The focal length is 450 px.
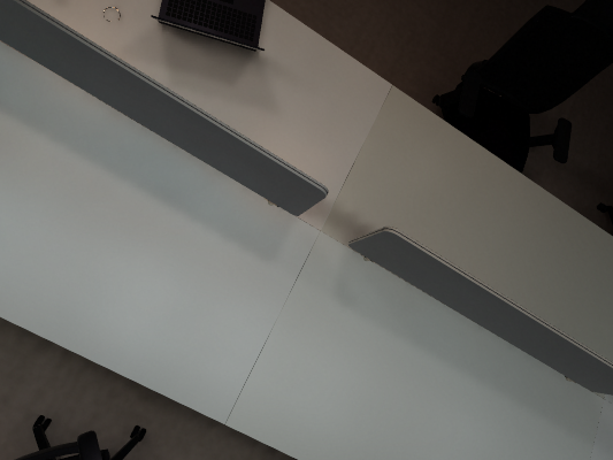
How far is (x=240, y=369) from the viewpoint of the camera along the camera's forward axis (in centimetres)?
145.1

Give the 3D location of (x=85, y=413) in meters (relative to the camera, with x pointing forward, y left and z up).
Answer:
(1.944, 0.945, -0.786)

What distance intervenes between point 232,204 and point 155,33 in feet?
2.132

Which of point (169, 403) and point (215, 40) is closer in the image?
point (215, 40)

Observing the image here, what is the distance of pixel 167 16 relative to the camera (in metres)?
1.578

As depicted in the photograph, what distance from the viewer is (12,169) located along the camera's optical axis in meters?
1.350

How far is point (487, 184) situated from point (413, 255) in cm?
70.2

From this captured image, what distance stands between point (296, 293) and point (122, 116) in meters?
0.819

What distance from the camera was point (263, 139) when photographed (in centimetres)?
162.5

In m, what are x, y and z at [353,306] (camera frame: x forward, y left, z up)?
(1.615, -0.168, -0.272)

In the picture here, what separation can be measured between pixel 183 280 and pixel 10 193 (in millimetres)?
559

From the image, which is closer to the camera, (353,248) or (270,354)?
(270,354)

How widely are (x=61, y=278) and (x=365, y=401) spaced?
1.050 metres

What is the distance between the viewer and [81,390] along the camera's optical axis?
1955 mm

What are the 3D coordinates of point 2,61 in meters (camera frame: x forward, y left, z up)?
(1.398, 0.935, 0.519)

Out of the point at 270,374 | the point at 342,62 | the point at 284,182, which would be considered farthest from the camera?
the point at 342,62

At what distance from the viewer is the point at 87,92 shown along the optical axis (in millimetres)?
1430

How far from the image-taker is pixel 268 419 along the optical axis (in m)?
1.450

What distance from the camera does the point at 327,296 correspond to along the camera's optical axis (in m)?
1.591

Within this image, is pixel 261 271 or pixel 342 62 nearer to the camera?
pixel 261 271

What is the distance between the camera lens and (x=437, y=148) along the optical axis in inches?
73.29

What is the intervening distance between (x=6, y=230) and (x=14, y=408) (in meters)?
0.976

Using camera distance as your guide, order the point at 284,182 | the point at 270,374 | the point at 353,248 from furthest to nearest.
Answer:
1. the point at 353,248
2. the point at 270,374
3. the point at 284,182
